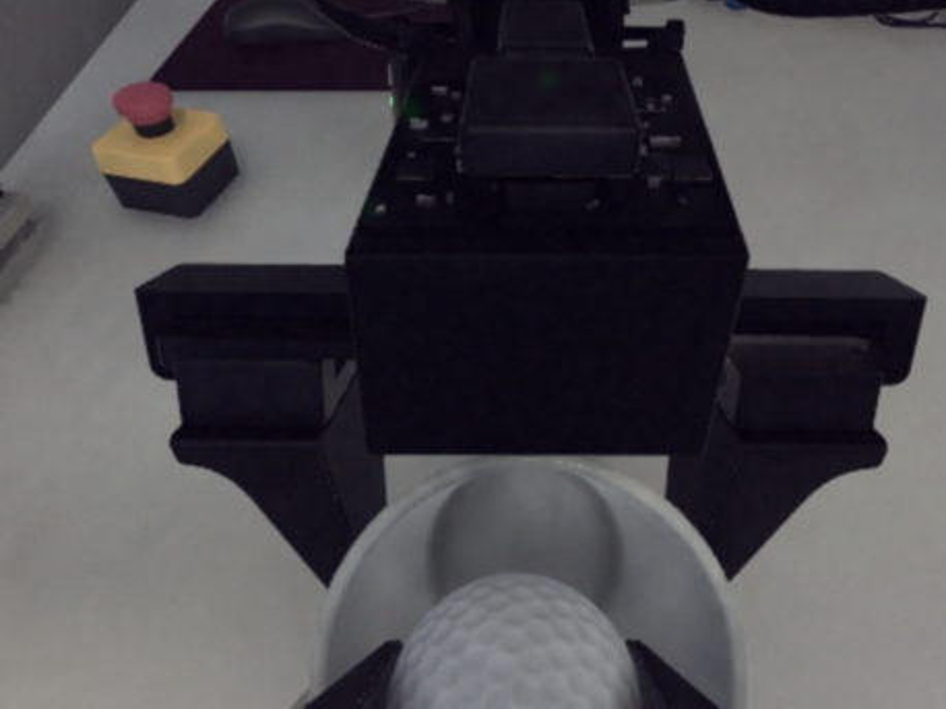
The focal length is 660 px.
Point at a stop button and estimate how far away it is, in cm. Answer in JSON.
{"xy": [158, 145], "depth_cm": 49.4}
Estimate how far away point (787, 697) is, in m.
0.297
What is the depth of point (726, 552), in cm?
15.3
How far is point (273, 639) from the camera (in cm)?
31.2
